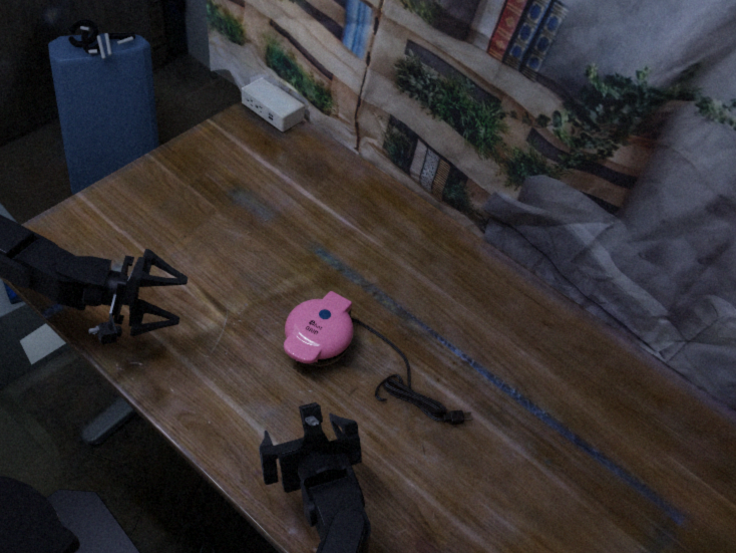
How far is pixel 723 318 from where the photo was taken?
124.8 cm

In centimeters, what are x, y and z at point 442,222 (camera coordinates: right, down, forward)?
(15.9, -11.6, 157.6)

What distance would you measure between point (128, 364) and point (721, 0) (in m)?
1.066

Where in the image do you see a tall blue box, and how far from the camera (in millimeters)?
[91, 101], 2364 millimeters

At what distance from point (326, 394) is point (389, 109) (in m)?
0.595

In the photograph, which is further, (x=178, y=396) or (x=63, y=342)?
(x=63, y=342)

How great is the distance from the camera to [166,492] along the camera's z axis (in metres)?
2.035

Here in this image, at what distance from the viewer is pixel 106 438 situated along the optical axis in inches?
82.01

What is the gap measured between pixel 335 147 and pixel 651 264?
29.35 inches

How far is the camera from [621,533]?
1.194m

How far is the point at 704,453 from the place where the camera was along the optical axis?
129.9 centimetres

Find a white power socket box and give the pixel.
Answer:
[271,110]

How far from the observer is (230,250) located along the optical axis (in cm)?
146.9

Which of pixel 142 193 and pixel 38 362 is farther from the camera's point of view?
pixel 38 362

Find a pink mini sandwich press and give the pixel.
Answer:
(311,325)

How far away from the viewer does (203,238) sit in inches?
58.30

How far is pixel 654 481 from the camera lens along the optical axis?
1.256m

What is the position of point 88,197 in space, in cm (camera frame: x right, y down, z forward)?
(-57.4, -16.3, 151.7)

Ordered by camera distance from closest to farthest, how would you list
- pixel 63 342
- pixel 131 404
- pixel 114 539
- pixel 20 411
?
pixel 131 404
pixel 114 539
pixel 63 342
pixel 20 411

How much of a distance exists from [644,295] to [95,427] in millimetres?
1533
